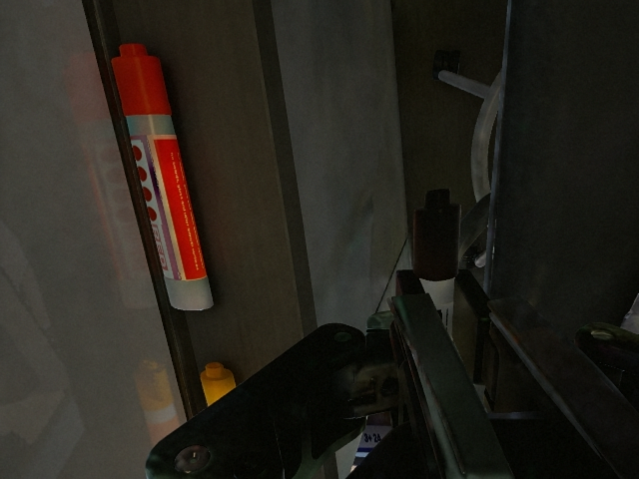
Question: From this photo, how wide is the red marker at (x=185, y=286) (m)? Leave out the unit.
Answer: 0.02

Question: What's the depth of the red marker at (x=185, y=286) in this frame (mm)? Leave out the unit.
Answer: 229

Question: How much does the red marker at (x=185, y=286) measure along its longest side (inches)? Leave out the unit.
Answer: 4

